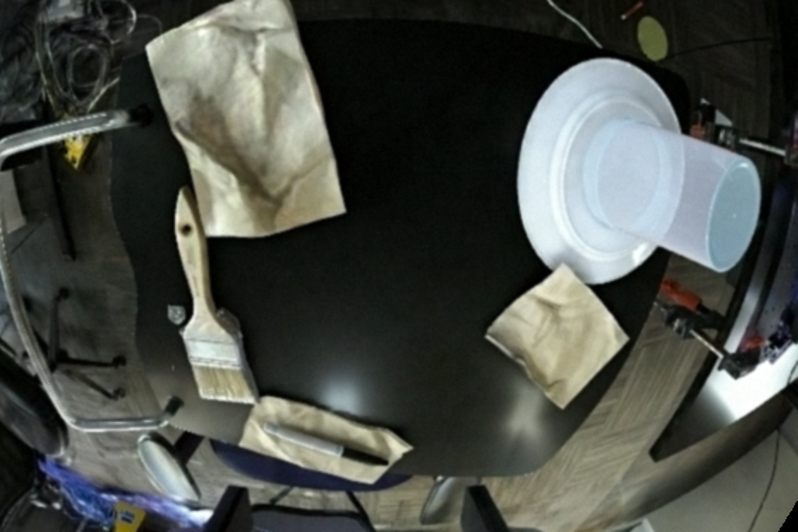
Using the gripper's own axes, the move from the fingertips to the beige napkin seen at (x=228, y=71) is 8.5 centimetres left, 21.7 centimetres up and 8.5 centimetres forward.
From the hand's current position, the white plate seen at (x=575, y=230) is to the right.
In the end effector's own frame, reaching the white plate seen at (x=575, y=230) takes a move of 16.8 centimetres right, 11.3 centimetres up and 11.4 centimetres forward.
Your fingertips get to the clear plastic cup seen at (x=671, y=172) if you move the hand 17.6 centimetres right, 14.0 centimetres up and 1.8 centimetres forward.
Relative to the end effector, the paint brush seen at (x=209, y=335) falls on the left.
